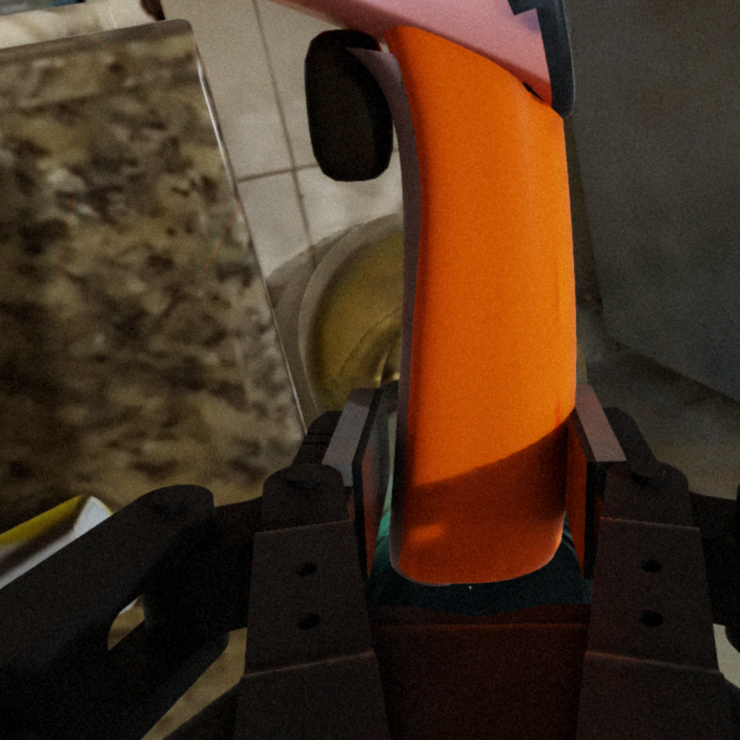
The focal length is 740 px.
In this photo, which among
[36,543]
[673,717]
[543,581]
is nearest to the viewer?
[673,717]

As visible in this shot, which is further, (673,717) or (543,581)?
(543,581)

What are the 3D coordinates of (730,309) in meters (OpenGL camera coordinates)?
(0.452, 0.075, -0.874)

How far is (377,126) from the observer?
0.416ft

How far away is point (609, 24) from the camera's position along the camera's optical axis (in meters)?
0.955

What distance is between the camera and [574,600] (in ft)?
1.942

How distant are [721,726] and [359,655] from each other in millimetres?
32

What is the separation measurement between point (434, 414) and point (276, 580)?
54 mm

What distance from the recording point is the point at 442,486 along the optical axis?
0.450 feet

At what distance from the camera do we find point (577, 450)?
12.8cm

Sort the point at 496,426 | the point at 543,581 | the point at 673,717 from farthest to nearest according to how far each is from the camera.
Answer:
the point at 543,581 → the point at 496,426 → the point at 673,717

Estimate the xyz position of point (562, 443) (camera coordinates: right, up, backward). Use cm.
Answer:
(3.6, -1.4, -13.6)

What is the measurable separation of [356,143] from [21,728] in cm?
9.3

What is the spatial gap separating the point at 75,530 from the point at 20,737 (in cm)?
29.3

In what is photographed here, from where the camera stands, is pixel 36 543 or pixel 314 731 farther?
pixel 36 543

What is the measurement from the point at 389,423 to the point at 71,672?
649mm

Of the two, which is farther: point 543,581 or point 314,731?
point 543,581

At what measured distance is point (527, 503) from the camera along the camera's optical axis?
137mm

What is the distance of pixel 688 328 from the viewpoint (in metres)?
0.991

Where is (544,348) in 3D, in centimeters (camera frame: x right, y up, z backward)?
(3.1, 0.4, -12.7)

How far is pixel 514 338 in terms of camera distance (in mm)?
126

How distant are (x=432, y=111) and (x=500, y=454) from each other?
2.40 inches

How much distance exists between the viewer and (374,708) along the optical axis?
6.4 centimetres
